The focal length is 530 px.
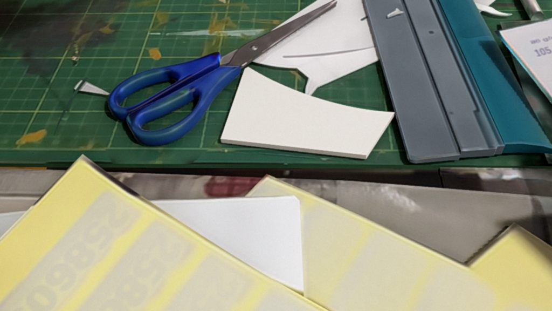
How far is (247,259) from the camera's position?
0.225 m

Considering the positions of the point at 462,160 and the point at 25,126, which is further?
the point at 25,126

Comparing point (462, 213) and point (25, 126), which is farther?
point (25, 126)

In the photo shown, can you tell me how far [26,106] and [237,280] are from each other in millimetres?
178

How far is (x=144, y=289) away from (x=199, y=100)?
11.6 cm

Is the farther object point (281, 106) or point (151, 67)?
point (151, 67)

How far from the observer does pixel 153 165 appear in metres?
0.276

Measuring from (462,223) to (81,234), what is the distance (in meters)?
0.169

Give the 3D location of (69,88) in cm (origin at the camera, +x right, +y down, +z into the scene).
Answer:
(-12.3, -4.0, 31.8)

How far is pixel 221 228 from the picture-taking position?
0.234 meters

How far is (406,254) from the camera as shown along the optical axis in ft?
0.741

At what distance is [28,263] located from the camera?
0.734ft

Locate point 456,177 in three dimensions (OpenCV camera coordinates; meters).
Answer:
(0.089, 0.011, 0.263)

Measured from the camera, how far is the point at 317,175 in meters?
0.269

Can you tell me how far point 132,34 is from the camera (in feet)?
1.156

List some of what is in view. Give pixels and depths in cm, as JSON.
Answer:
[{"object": "blue handled scissors", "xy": [204, 80], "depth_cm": 30.3}, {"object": "white offcut", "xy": [304, 126], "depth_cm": 28.2}]

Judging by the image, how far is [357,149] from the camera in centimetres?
26.9

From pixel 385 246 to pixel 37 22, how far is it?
284 millimetres
